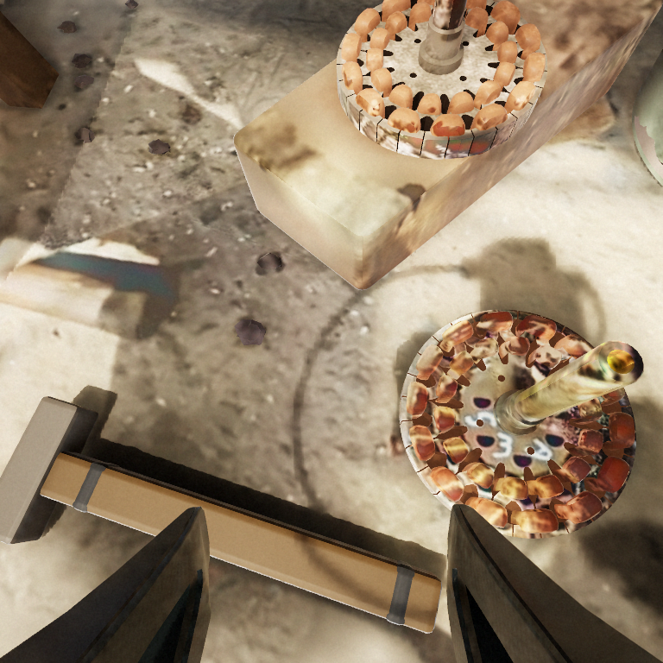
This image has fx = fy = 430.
Operator: In the wrist camera's image, what's the vertical gap between the surface at <280, 212> and the gripper's pointing direction? I need it in inches.
Robot: up by 1.6
Operator: Which is closest to the gripper fingers — the orange segmented disc @ <420, 81> or the small stator @ <549, 399>?
Robot: small stator
Operator: How far does the TCP still need to travel forward to reach the level of the hammer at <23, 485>? I need it in inches. Digits only.
Robot: 4.9
Operator: Is moving up or moving down in the wrist cam view what aims the gripper at the surface at <470, 100>?
Robot: up
Operator: Tool tip moves 20 inches along its heading. Still short of the surface at <405, 209> afterwards? (yes/no)
Robot: No
Operator: What direction, left or right, puts the gripper in line with the hammer?
Robot: left
Operator: Is the surface at <280, 212> located on the left relative to the gripper in this image? (yes/no)
Robot: Yes
